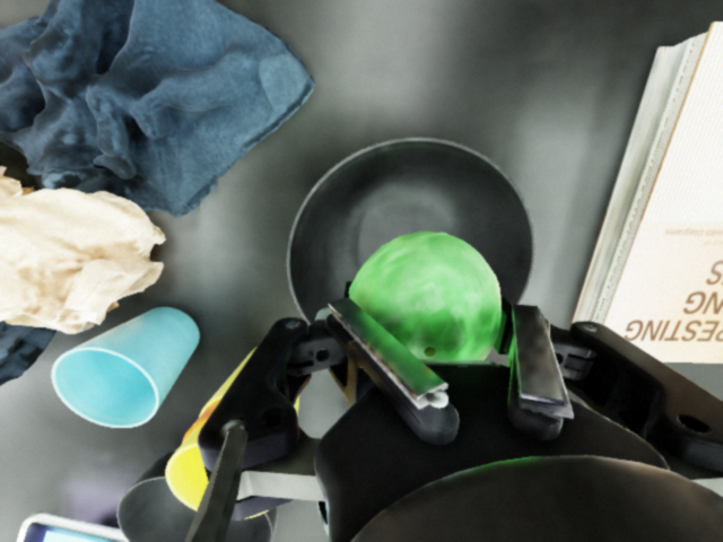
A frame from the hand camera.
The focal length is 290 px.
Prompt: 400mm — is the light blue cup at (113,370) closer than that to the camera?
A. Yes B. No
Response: A.

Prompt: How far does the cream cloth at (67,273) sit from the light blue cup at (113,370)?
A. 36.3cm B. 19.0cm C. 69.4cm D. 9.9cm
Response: D.

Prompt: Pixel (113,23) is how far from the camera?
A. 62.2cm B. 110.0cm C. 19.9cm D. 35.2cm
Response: C.

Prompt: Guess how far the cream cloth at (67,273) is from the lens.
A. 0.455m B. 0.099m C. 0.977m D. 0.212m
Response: D.

